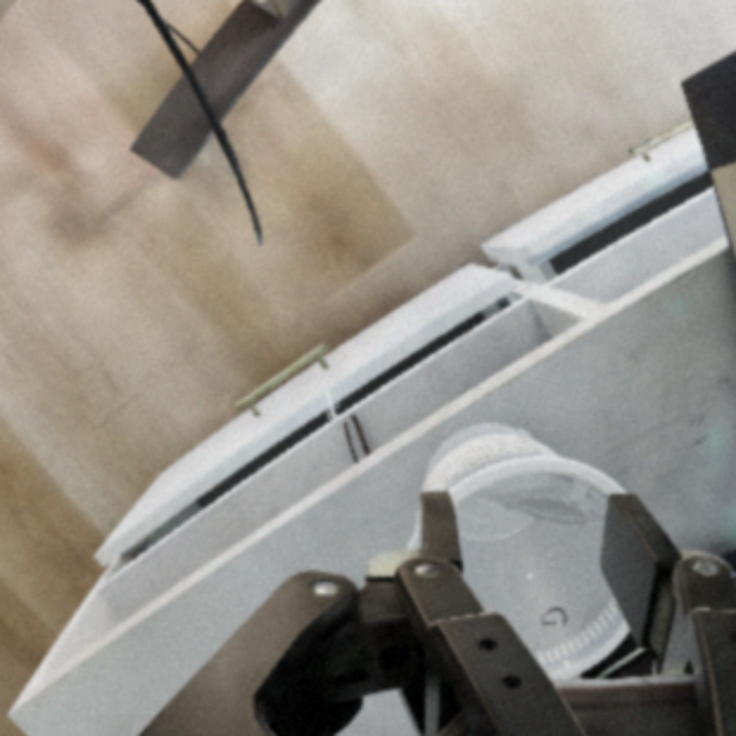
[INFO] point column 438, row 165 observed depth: 39 inches.
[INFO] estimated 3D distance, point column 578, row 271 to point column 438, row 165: 17 inches.
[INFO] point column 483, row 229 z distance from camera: 40 inches.
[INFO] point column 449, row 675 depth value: 3 inches.
